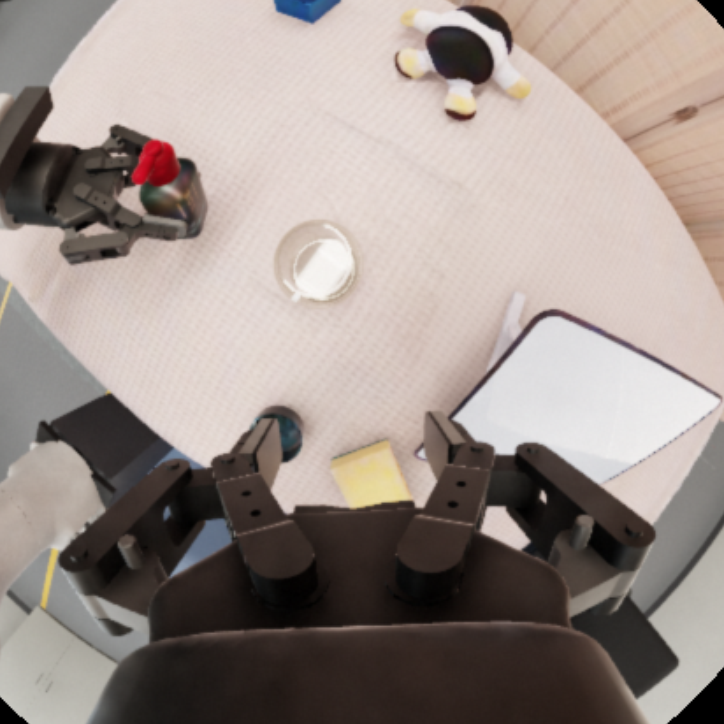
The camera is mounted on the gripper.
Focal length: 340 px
[request] Say the depth of the jar at (327,260). I need it in centimeters.
[reply] About 33 cm.
[request] How far is the dark bottle at (160,199) from where the picture was taken? I need it in centimeters.
[reply] About 20 cm.
[request] How far away from the viewer does point (559,289) sit? I need it in centimeters.
[reply] About 36 cm.
[request] How far from the dark bottle at (160,199) is the jar at (327,260)? I need it in centimeters.
[reply] About 18 cm.
[request] Guess how far point (248,380) is from the lens. I need it in centimeters.
[reply] About 36 cm.
[request] What's the distance to point (454,401) from the camera position? I need it in centimeters.
[reply] About 38 cm.
[request] Is the gap between the camera and point (204,434) smaller than 87 cm? Return a boolean.
[reply] True
